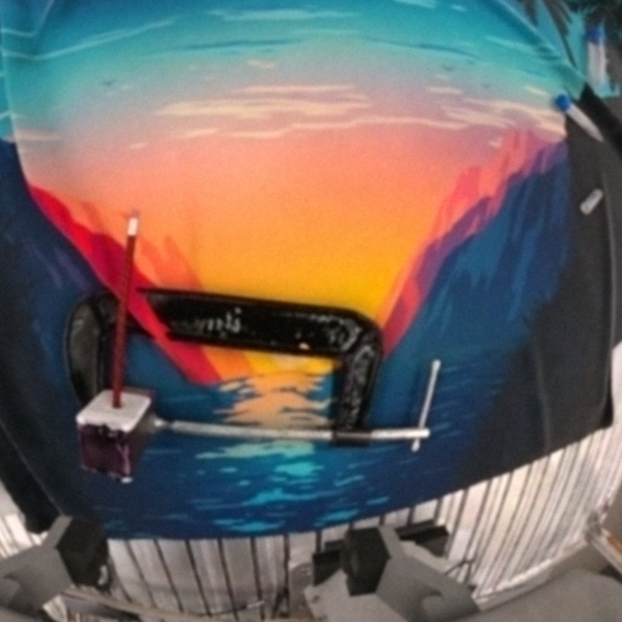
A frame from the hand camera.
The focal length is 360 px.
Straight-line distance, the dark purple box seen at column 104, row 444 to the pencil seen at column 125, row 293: 12 cm.
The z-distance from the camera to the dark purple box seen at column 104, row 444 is 23 cm.
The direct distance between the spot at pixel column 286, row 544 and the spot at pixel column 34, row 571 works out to 40 cm.
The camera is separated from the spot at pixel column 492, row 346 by 37 cm.
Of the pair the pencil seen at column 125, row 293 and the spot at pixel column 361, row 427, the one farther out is the spot at pixel column 361, row 427.
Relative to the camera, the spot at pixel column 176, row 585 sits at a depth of 37 cm.
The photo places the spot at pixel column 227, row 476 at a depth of 34 cm.
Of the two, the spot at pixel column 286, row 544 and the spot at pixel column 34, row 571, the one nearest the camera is the spot at pixel column 34, row 571.
